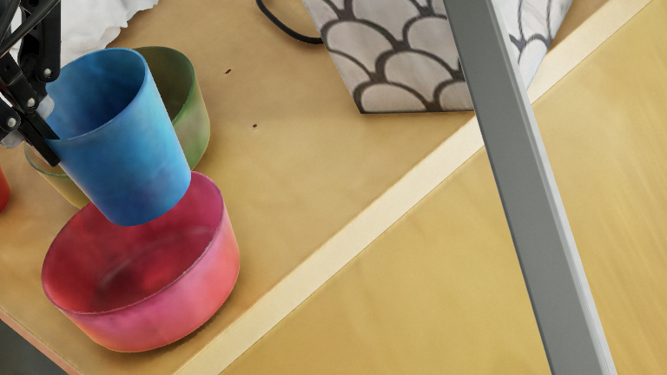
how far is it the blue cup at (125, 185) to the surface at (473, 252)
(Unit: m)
0.23
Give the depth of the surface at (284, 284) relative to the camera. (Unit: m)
1.47
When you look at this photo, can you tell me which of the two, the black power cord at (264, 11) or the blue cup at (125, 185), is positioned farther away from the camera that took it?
black power cord
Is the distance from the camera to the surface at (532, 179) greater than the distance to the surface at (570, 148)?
no
